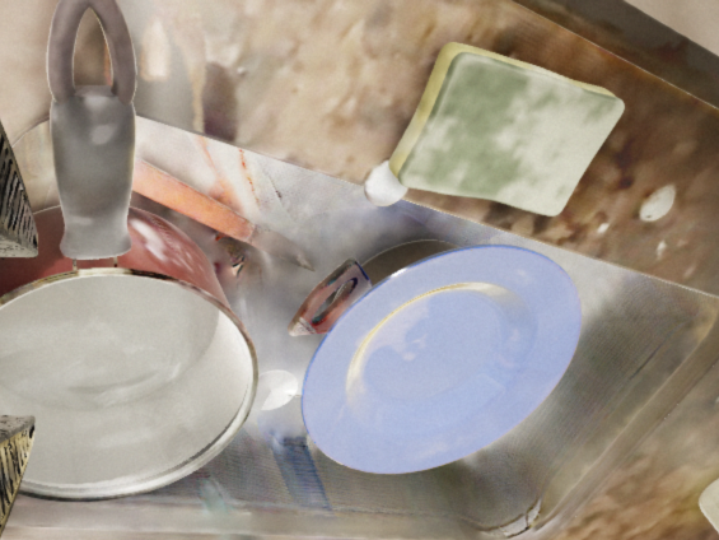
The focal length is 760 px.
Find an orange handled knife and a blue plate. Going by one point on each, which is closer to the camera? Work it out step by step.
Orange handled knife: at (266, 238), depth: about 55.4 cm
Blue plate: at (494, 333), depth: about 61.6 cm
Comparison: 55.4 < 61.6
Closer: orange handled knife
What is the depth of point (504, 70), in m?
0.35
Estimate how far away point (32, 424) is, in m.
0.19
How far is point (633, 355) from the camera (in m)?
0.67
